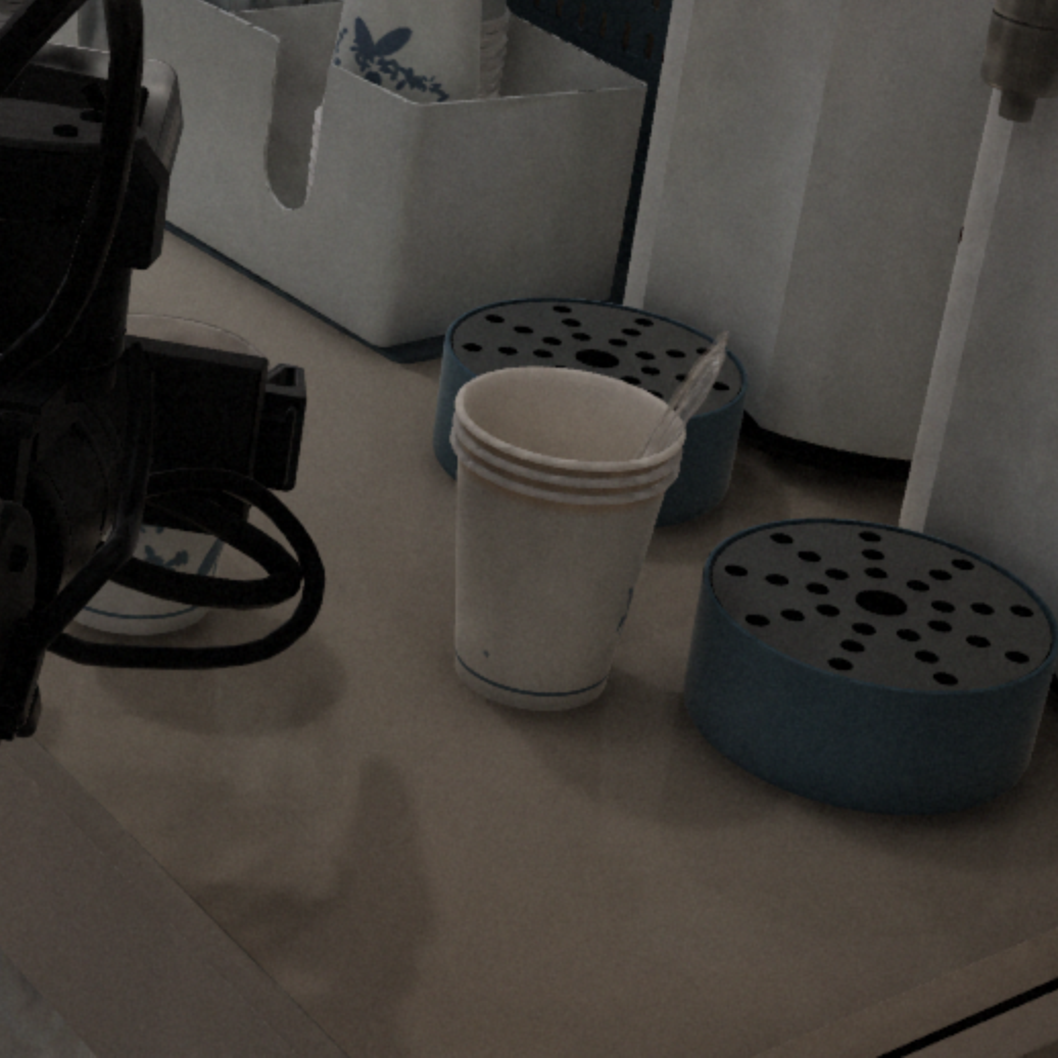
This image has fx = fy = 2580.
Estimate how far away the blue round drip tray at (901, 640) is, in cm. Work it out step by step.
Actual span ~ 11.3 cm
Edge pixels: (692, 627), (1043, 705)
Apparent span = sqrt((1043 - 692)**2 + (705 - 627)**2) = 360 px
Depth = focal length * actual span / apparent span = 2580 * 11.3 / 360 = 81.0 cm
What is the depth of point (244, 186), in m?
1.113
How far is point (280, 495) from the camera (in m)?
0.939
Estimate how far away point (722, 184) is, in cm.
101.7
